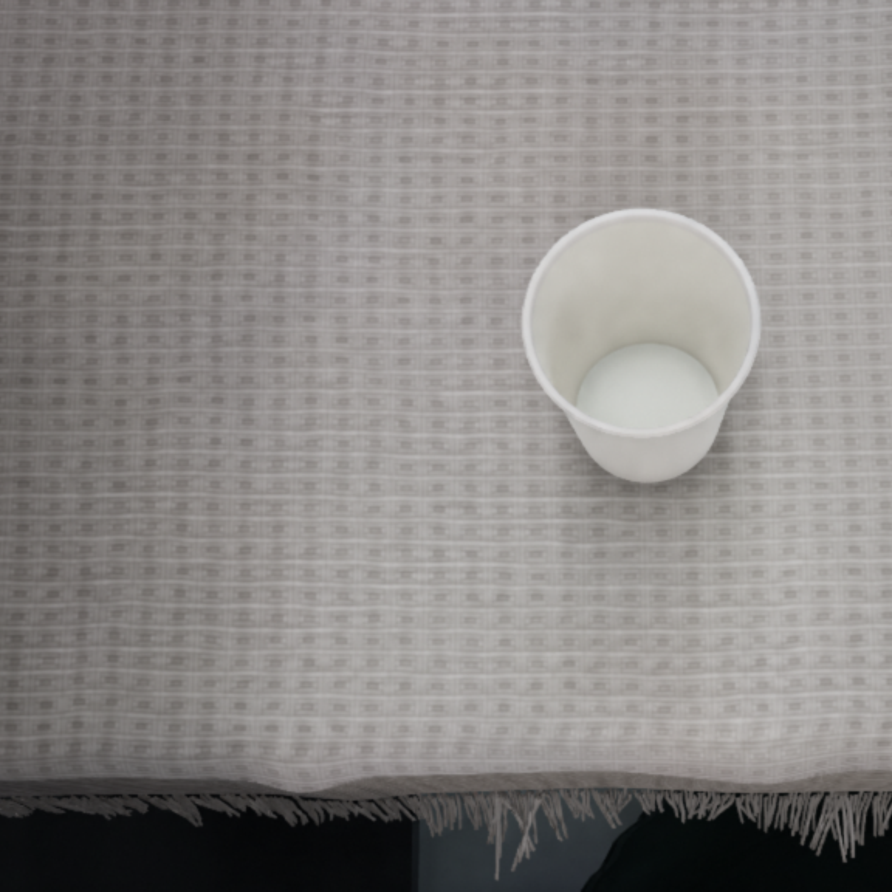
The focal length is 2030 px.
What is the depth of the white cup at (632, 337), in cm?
68.2
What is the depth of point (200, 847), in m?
1.235
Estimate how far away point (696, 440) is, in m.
0.668
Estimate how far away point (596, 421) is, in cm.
61.9
